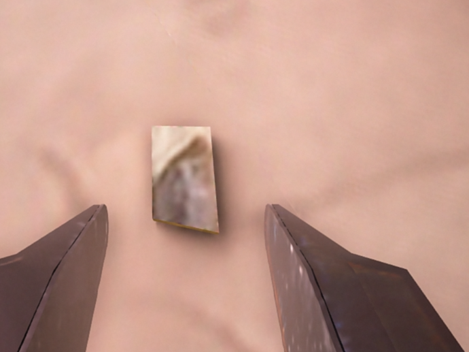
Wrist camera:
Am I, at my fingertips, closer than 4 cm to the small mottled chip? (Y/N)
Y.

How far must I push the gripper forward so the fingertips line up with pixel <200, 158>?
2.2 cm.

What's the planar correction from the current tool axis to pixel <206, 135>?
0.4 cm right, then 0.8 cm up.

